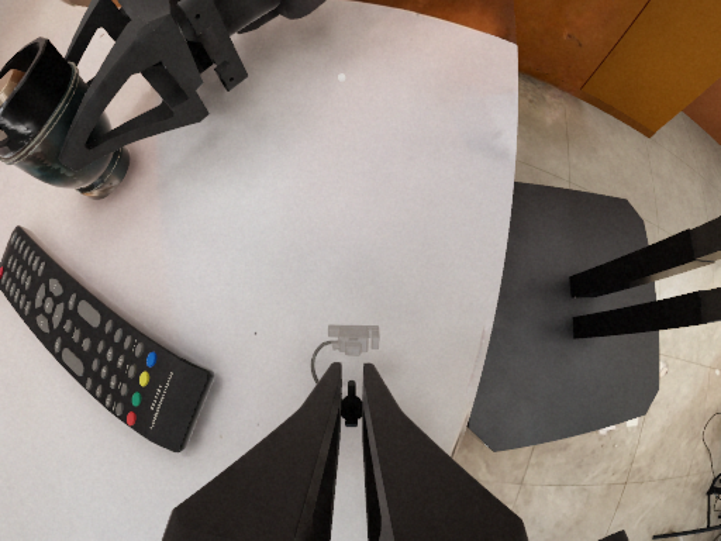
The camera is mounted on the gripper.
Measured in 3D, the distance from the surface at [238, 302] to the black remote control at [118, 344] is 66 mm.
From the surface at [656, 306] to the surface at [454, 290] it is 501 mm.
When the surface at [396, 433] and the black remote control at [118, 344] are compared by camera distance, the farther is the black remote control at [118, 344].
